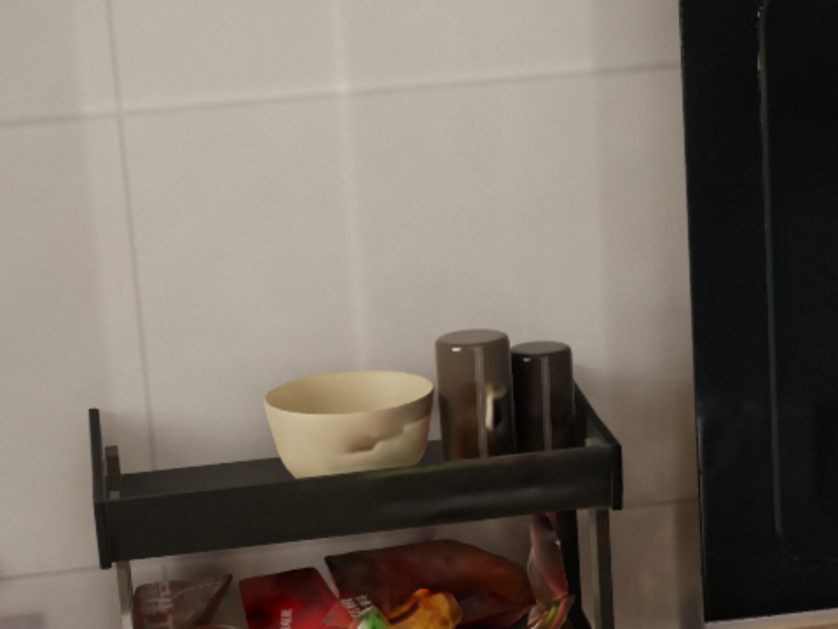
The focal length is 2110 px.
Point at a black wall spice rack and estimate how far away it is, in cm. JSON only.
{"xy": [561, 476], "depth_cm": 127.4}
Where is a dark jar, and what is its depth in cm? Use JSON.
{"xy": [491, 427], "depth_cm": 129.5}
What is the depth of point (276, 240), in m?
1.380
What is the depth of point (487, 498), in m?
1.271
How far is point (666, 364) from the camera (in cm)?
143.7
